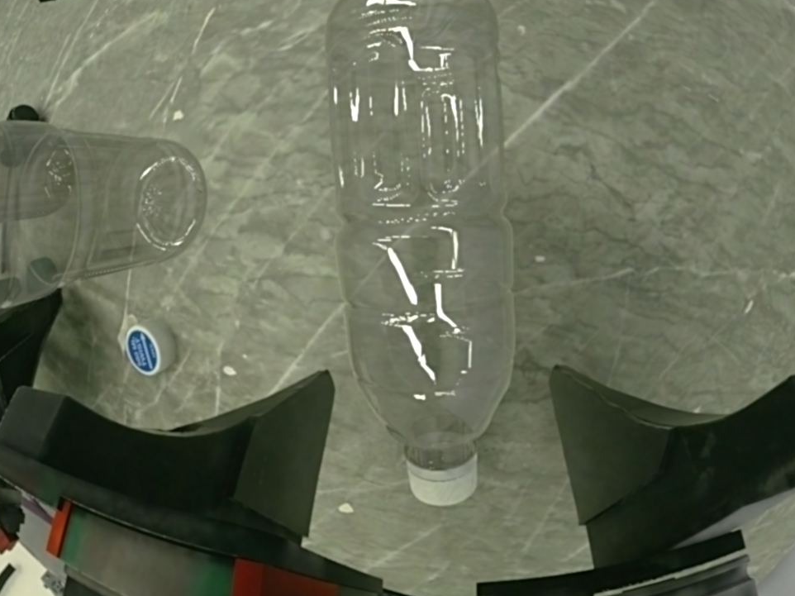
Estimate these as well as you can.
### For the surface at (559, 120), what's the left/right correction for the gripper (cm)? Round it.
Maybe 5 centimeters right.

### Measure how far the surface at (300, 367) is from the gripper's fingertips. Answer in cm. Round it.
Close to 9 centimeters.

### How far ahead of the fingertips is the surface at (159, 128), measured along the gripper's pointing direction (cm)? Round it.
Approximately 10 centimeters.

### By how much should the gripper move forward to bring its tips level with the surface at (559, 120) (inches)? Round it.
3 inches along the approach axis.

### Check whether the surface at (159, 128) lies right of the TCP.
No

